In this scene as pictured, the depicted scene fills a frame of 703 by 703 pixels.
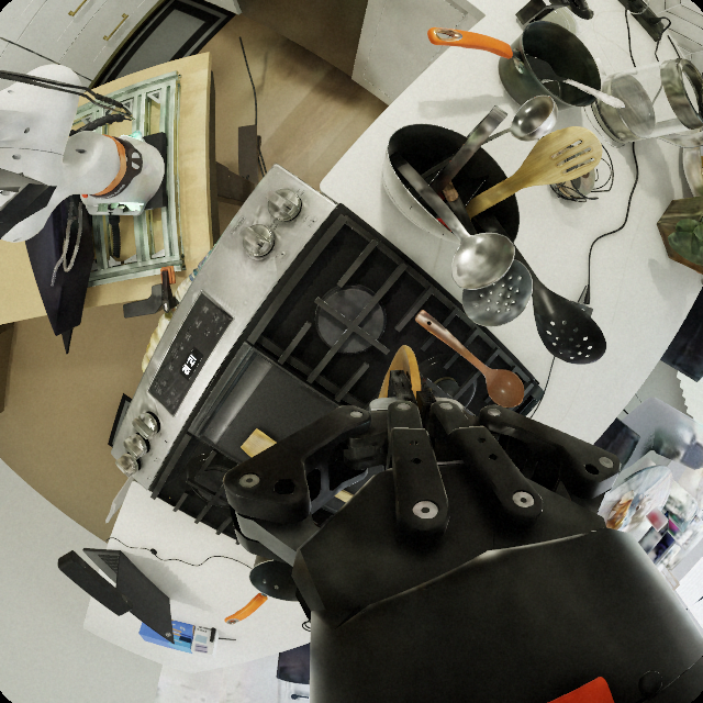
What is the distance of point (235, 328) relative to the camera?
552 mm

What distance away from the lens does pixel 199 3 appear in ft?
2.86

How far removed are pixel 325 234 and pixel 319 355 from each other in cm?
22.3

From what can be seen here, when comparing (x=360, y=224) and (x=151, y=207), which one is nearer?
(x=360, y=224)

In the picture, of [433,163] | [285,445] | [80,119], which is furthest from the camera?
[80,119]

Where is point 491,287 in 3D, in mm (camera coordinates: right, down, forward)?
(156, -71, 348)

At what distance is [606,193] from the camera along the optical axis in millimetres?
508

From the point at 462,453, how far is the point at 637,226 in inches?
32.38

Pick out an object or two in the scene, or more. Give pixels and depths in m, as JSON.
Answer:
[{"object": "stove grate", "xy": [349, 399], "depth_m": 0.612}, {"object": "griddle plate", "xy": [245, 392], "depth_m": 0.580}, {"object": "black slotted spoon", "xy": [544, 299], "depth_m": 0.353}, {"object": "metal utensil", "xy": [483, 254], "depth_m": 0.351}, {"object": "wooden spoon", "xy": [508, 388], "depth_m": 0.589}]

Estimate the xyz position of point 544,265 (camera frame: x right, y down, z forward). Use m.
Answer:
(0.368, -0.165, 0.557)

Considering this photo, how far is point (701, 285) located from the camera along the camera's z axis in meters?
0.60

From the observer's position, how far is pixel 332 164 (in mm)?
1266

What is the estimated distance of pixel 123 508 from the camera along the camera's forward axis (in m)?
0.70

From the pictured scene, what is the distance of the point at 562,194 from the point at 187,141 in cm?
79.3

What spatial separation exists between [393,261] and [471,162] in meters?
0.21

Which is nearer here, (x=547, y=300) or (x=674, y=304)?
(x=547, y=300)

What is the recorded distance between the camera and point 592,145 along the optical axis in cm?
24.5

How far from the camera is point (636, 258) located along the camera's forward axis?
0.56m
